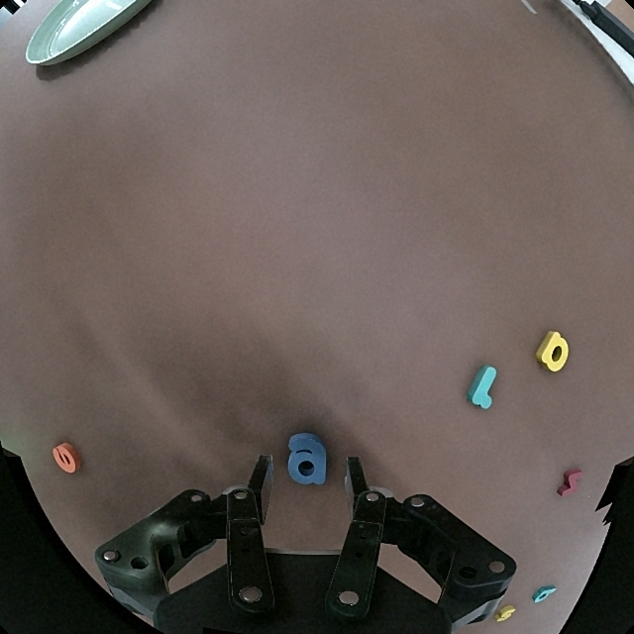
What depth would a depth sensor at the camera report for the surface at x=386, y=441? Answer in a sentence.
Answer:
The surface at x=386, y=441 appears at a camera distance of 17.9 centimeters.
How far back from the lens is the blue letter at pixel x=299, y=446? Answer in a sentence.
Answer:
The estimated depth of the blue letter at pixel x=299, y=446 from the camera is 17.1 centimeters.
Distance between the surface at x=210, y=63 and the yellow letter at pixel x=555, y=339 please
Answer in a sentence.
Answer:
From the surface at x=210, y=63 to the yellow letter at pixel x=555, y=339 it is 32.4 centimeters.
